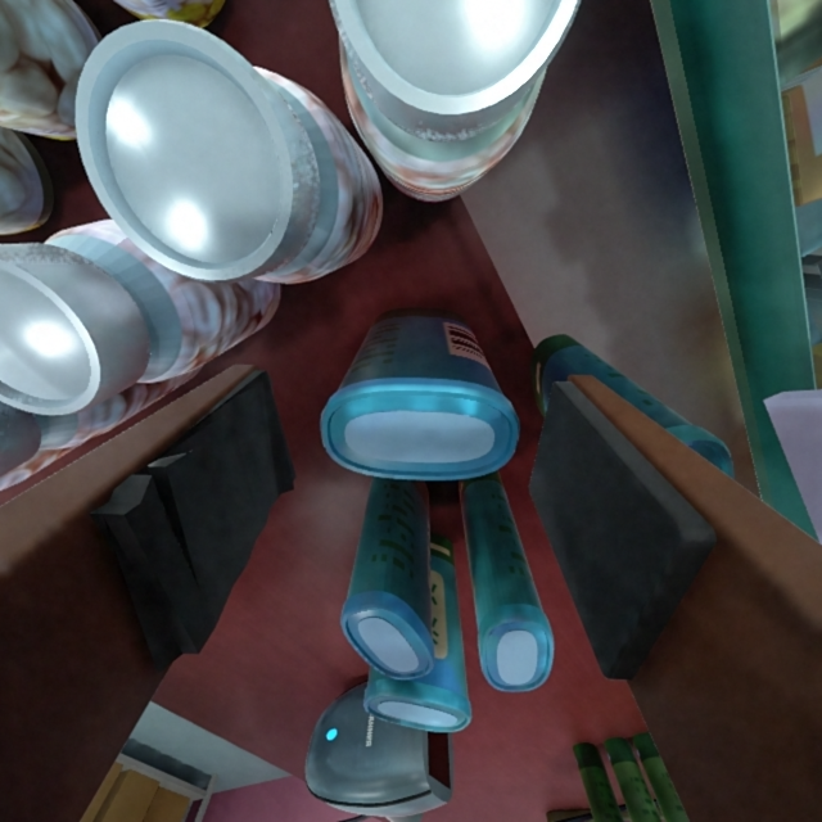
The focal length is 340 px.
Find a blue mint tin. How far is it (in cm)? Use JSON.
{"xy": [434, 369], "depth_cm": 7.4}
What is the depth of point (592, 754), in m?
0.295
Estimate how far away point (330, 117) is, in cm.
6.4
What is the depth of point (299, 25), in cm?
9.7
